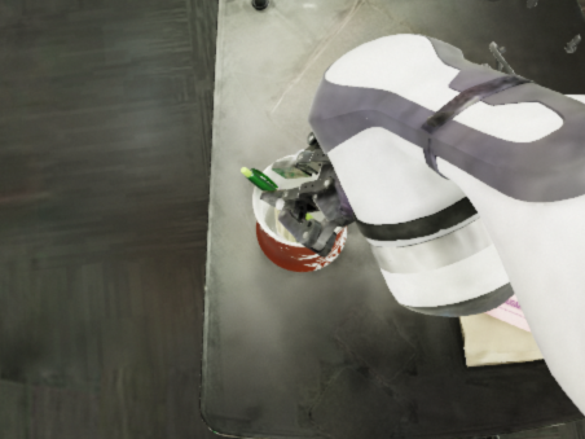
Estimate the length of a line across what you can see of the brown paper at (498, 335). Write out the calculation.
Physical span ~ 3.4 cm
Edges: (498, 318), (499, 353)
Apparent span = sqrt((499 - 498)**2 + (353 - 318)**2) = 35 px
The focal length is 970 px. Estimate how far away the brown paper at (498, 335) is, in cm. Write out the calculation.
Depth = focal length * physical span / apparent span = 970 * 3.4 / 35 = 94.2 cm
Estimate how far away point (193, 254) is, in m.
2.03
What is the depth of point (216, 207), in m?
1.01
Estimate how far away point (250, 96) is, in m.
1.05
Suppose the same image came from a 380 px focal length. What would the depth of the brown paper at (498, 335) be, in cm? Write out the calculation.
Depth = focal length * physical span / apparent span = 380 * 3.4 / 35 = 36.9 cm
